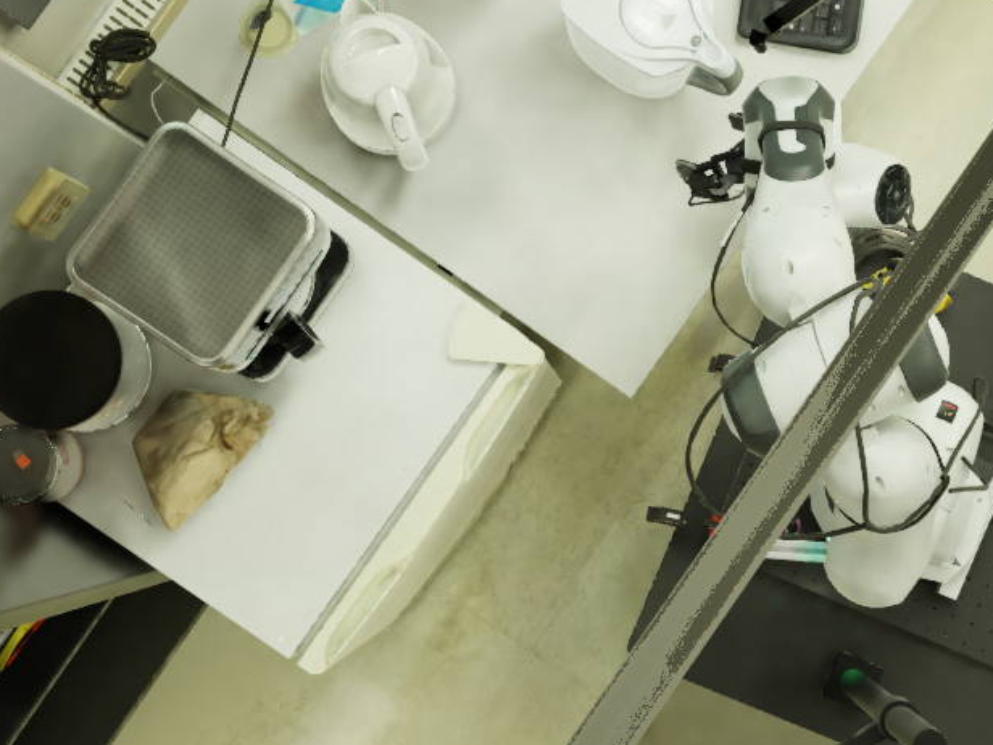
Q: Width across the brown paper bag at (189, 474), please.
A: About 0.15 metres, judging by the image.
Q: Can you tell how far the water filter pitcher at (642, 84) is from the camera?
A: I'd estimate 2.71 metres.
